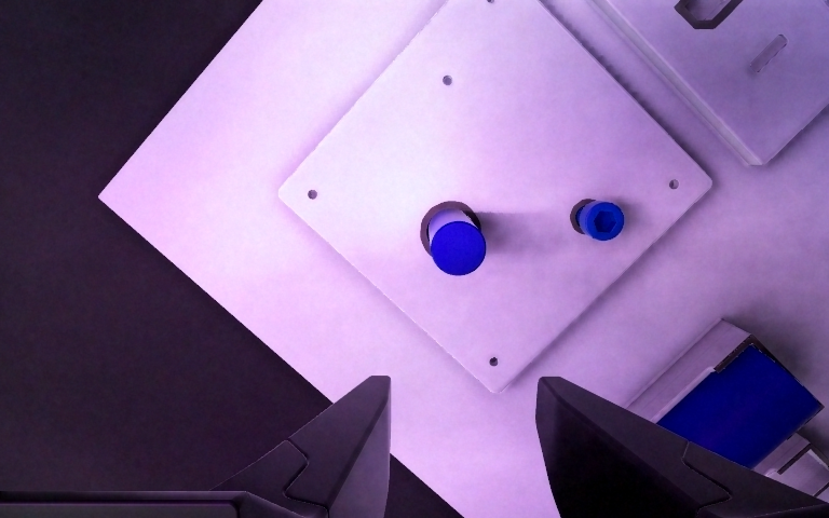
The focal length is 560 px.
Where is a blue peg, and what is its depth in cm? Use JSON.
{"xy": [458, 232], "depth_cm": 15.9}
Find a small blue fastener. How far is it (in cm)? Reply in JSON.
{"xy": [595, 218], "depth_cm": 18.5}
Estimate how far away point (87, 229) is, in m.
0.216
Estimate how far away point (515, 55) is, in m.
0.190
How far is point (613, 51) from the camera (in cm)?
19.8
